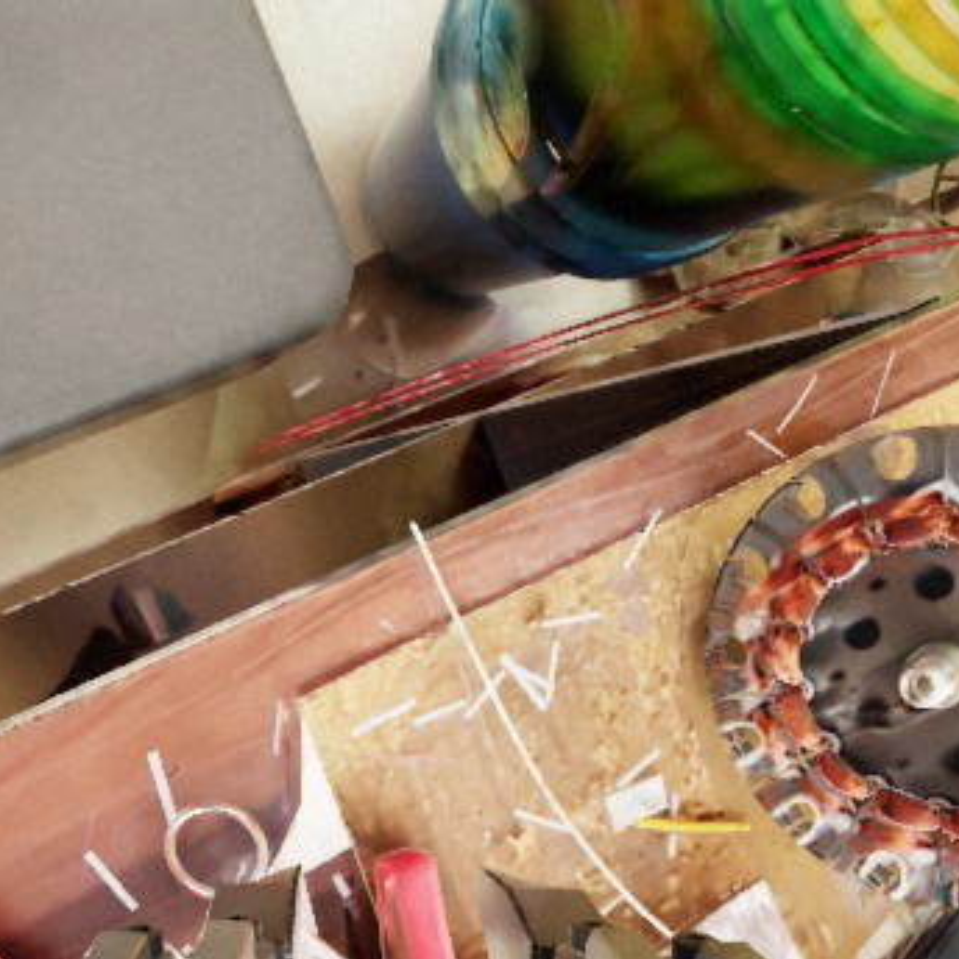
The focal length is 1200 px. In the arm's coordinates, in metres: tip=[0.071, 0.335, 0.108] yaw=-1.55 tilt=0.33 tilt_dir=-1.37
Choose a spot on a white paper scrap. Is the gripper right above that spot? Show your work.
White paper scrap: pixel (324, 832)
Spot straight below the gripper: (245, 789)
Gap right in the picture ≈ 0.022 m
Gap up in the picture ≈ -0.012 m
Picture right, in the arm's axes = (cos(yaw), sin(yaw)) = (cos(-1.55), sin(-1.55)) = (0.021, -1.000)
Picture up, in the arm's axes = (-sin(yaw), cos(yaw)) = (1.000, 0.021)
Move = gap right * picture right + gap up * picture up = 0.022 * (0.021, -1.000) + (-0.012) * (1.000, 0.021) = (-0.012, -0.022) m
Target = tip + move = (0.071, 0.335) + (-0.012, -0.022) = (0.059, 0.313) m
Length of the move = sqrt((-0.012)^2 + (-0.022)^2) = 0.025 m
Lined up (within 0.02 m)? 0.025 >= 0.02, so no
